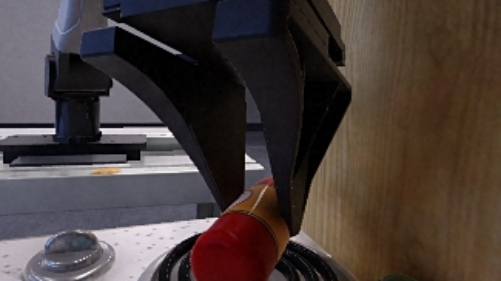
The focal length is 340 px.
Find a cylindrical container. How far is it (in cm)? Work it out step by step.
Pixel: (218, 266)
Edge pixels: (219, 216), (272, 270)
Size in pixels = sqrt((272 - 219)^2 + (270 - 216)^2) = 76 px
True size ≈ 3.1 cm
Distance from the camera = focal length * true size / size in pixels = 340 * 3.1 / 76 = 13.9 cm
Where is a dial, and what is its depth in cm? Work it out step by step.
Pixel: (87, 246)
Edge pixels: (71, 228), (71, 271)
Size in pixels = 271 - 228 = 43 px
True size ≈ 2.6 cm
Distance from the camera = focal length * true size / size in pixels = 340 * 2.6 / 43 = 20.6 cm
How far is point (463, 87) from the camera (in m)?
0.153
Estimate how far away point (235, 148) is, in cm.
18.5
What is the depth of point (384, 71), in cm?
19.7
